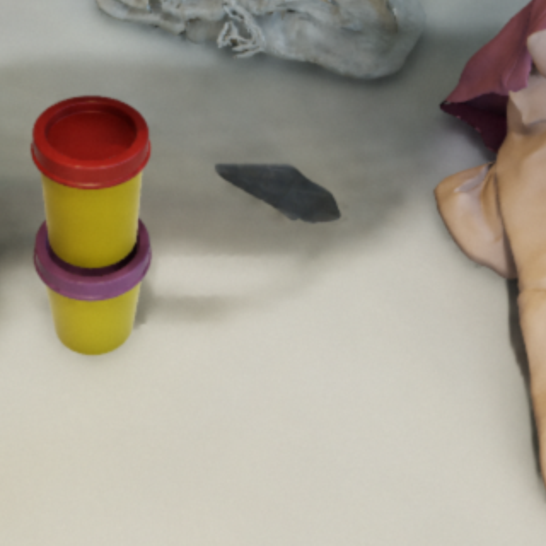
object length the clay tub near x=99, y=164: 0.07m
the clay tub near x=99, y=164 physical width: 0.04m
